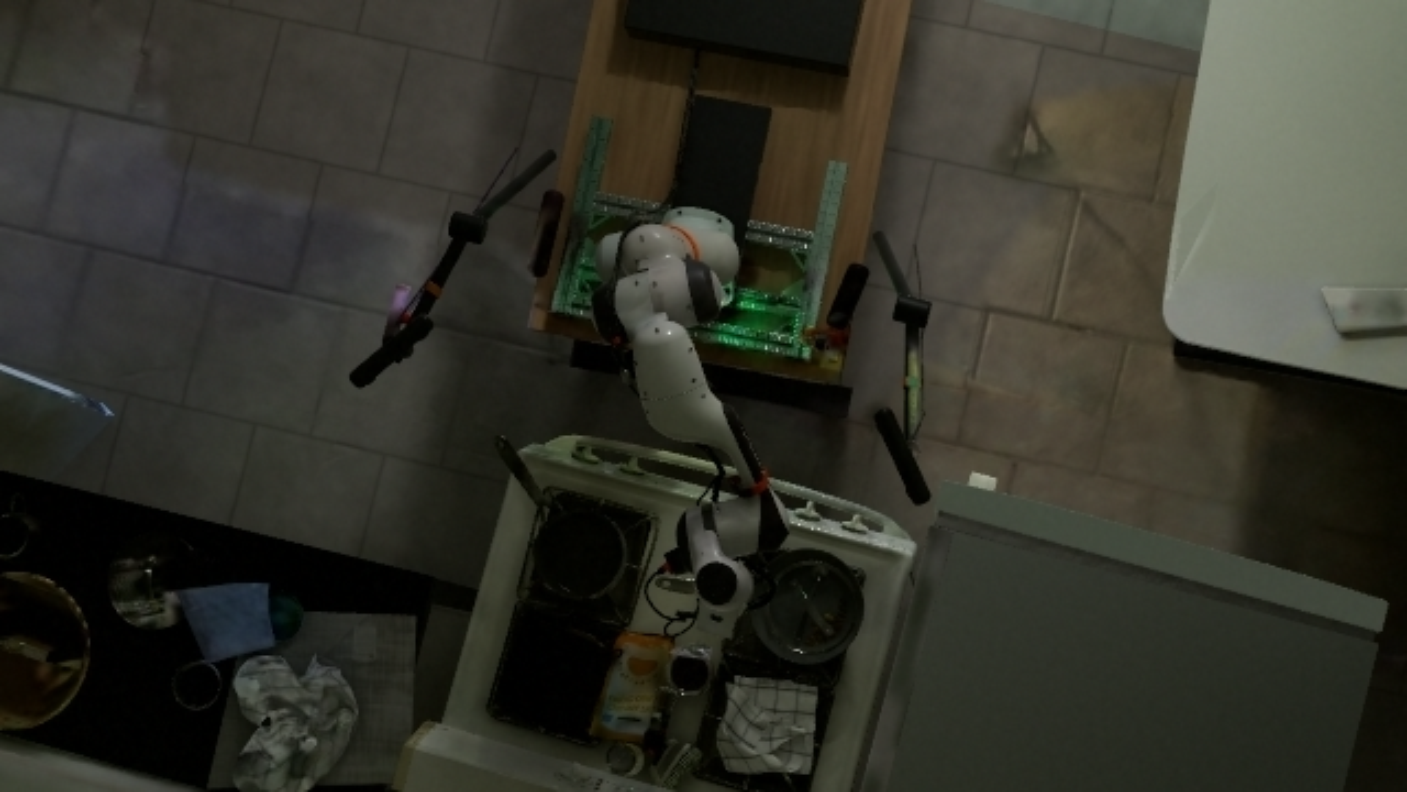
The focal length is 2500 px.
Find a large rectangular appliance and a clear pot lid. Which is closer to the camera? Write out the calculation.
Large rectangular appliance: at (1153, 557), depth ≈ 389.6 cm
Clear pot lid: at (803, 617), depth ≈ 449.1 cm
Comparison: 389.6 < 449.1
Closer to the camera: large rectangular appliance
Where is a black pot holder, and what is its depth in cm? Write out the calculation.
Position in the image: (570, 674)
Endpoints: (508, 657), (598, 695)
Apparent size = √((598 − 508)² + (695 − 657)²) = 98 px
Real size ≈ 17.7 cm
Distance = focal length × real size / apparent size = 2500 × 17.7 / 98 = 451.5 cm
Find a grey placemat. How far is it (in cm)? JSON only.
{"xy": [363, 639], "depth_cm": 479.5}
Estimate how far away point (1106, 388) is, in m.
5.462
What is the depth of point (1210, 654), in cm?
387.3
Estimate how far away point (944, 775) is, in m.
3.891
